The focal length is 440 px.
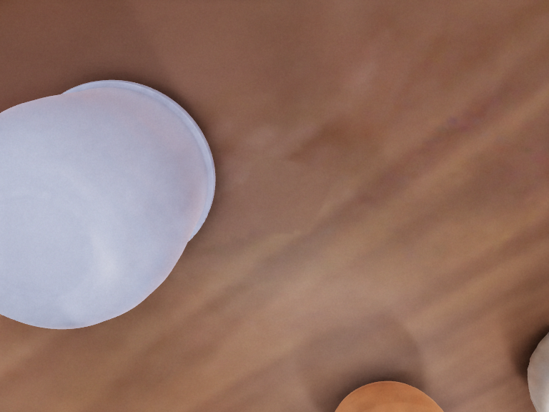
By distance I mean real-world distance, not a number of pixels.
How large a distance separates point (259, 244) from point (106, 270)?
0.060 meters

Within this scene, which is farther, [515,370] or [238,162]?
[515,370]

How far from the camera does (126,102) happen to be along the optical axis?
94 mm

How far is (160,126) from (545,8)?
10.2 cm

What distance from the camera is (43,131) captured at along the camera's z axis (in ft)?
0.237

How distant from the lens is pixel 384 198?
0.127 m

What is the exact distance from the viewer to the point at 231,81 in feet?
0.381

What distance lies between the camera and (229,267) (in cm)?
13.2

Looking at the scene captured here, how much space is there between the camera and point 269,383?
0.146 m

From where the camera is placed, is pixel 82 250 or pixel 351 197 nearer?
pixel 82 250

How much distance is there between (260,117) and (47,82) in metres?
0.057

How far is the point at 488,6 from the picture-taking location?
0.366ft

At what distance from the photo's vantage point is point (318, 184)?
125 millimetres

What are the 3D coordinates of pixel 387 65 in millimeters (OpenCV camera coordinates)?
(30, -37, 116)

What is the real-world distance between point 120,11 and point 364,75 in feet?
0.213

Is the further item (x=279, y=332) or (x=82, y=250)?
(x=279, y=332)

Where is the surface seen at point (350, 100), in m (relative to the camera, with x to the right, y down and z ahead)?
(0.021, -0.029, 0.118)
